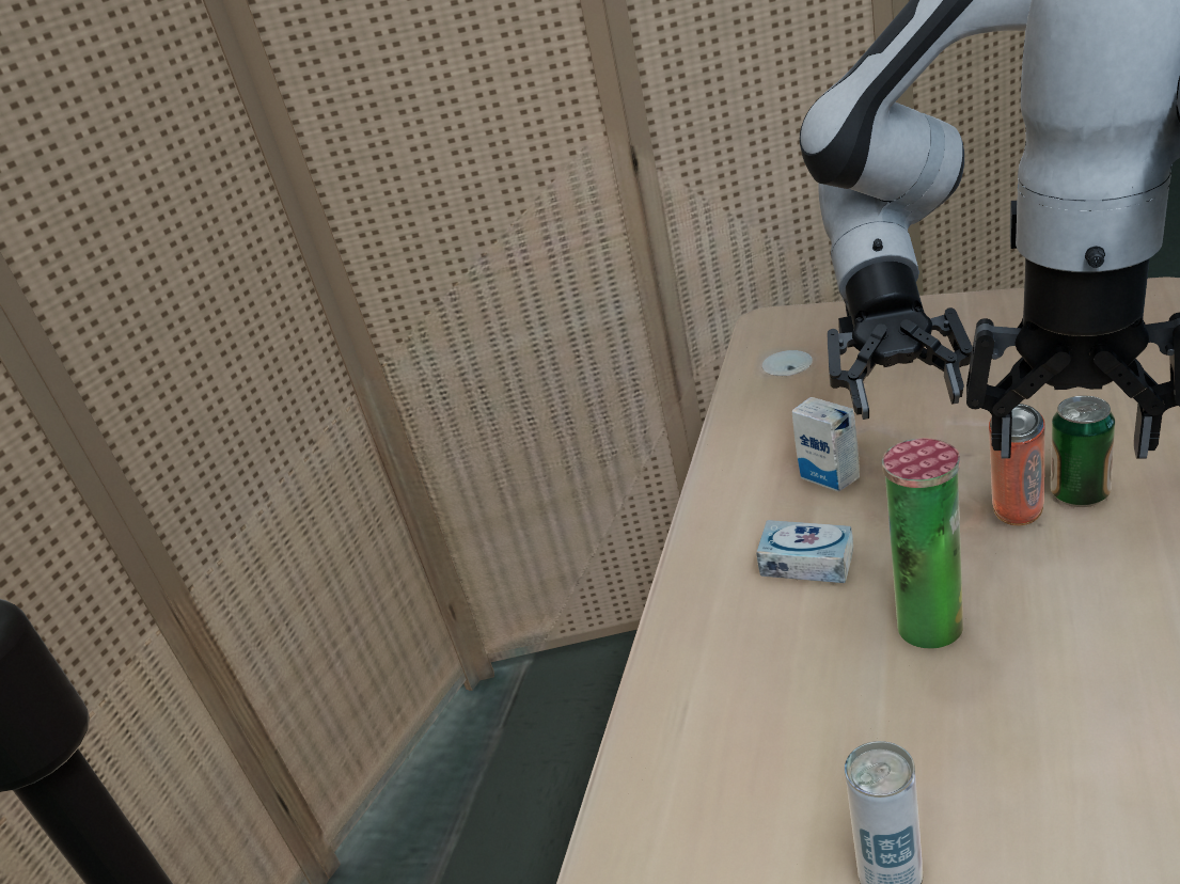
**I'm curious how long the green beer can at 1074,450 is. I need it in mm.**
I'd put the green beer can at 1074,450 at 125 millimeters.

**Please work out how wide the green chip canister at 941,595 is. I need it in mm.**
The green chip canister at 941,595: about 65 millimeters.

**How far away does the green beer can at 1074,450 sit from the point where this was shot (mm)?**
The depth is 1193 millimeters.

